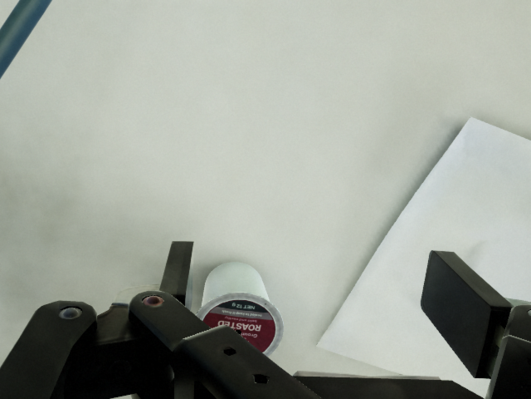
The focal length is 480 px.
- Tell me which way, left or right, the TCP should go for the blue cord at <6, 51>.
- left
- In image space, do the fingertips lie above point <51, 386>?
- yes
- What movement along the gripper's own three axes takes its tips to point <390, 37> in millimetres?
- 59 millimeters to the right, then 76 millimeters up, then 106 millimeters forward
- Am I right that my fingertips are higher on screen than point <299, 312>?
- yes
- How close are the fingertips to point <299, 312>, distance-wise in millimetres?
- about 158 millimeters
